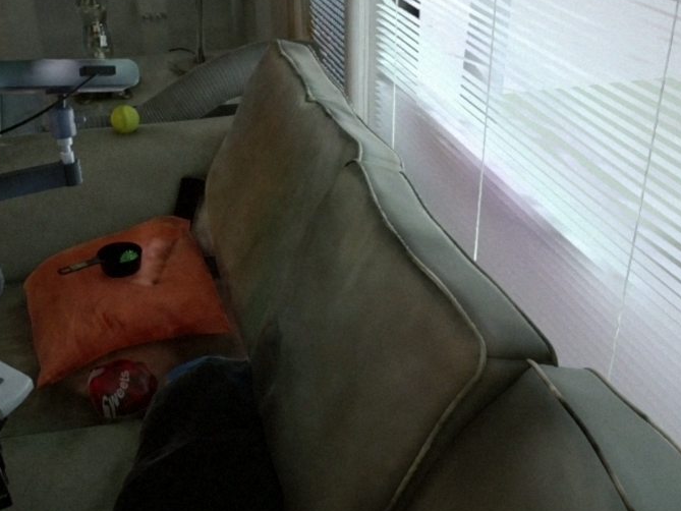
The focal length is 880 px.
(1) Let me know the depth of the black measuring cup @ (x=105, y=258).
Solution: about 173 cm
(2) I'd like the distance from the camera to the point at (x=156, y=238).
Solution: about 185 cm
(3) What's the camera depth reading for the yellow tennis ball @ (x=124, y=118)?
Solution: about 203 cm
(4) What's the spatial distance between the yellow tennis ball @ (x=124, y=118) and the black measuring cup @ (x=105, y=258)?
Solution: about 44 cm
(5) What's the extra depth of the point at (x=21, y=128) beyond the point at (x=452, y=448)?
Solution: about 126 cm
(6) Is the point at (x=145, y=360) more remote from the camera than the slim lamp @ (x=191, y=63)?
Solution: no
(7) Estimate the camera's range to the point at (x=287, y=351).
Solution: about 130 cm
